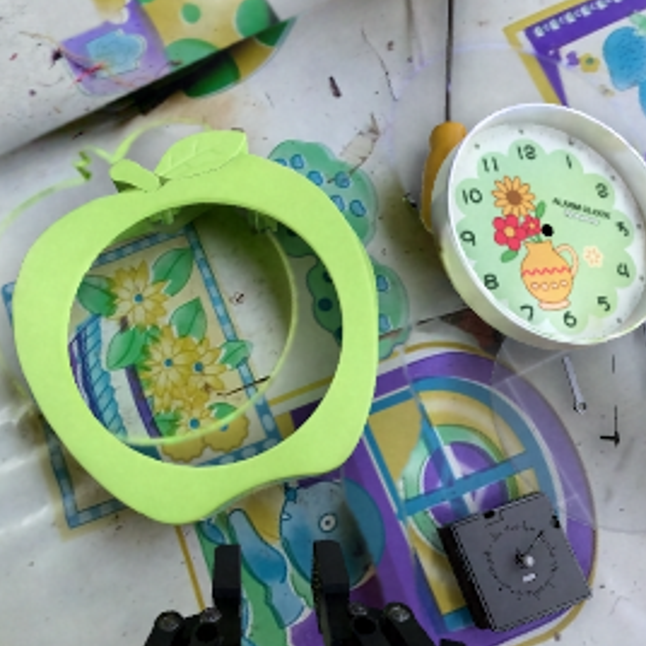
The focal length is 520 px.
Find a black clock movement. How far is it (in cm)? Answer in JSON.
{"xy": [512, 579], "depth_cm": 22.7}
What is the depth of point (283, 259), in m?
0.278
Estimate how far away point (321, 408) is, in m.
0.215
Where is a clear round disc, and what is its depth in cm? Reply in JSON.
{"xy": [541, 442], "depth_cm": 25.2}
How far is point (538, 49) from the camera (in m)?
0.290
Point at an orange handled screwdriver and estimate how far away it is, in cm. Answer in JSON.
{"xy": [439, 136], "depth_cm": 26.6}
